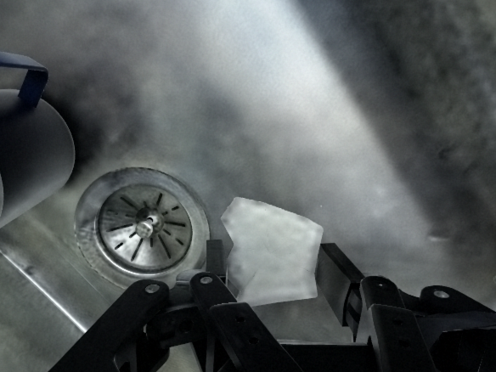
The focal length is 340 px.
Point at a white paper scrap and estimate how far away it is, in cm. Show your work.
Location: (269, 238)
Opposite edges: (228, 253), (320, 243)
Apparent size = √((320 - 228)² + (253 - 243)²) = 93 px
Real size ≈ 4.3 cm
Distance = focal length · real size / apparent size = 340 · 4.3 / 93 = 15.7 cm
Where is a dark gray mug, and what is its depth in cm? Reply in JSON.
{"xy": [28, 129], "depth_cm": 21.8}
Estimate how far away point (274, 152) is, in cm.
26.8
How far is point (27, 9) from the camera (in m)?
0.246
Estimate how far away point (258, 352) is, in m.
0.082
